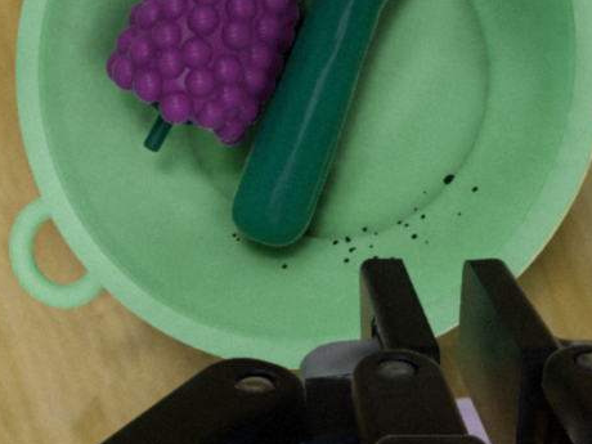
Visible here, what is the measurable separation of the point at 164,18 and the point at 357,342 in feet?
0.520

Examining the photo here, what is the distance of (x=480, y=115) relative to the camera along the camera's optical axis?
0.289m

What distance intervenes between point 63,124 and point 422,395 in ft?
0.612

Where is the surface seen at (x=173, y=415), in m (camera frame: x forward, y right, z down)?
(0.110, -0.014, 0.023)

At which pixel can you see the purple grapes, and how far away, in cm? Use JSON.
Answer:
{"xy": [234, 7], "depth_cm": 27.0}

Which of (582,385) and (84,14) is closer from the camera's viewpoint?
(582,385)

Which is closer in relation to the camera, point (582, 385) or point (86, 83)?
point (582, 385)

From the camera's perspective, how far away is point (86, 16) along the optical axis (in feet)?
0.925

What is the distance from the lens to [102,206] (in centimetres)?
27.9

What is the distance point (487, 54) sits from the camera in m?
0.286

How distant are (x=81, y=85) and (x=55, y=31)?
20mm

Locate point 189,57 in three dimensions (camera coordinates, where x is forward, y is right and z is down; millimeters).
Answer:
(268, -30, -46)

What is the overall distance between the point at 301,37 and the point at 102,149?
0.069 m

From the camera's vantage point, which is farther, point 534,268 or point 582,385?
point 534,268

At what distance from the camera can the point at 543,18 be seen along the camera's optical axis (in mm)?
261

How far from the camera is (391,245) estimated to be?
11.48 inches

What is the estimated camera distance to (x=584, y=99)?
229mm

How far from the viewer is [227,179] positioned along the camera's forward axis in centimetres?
31.0
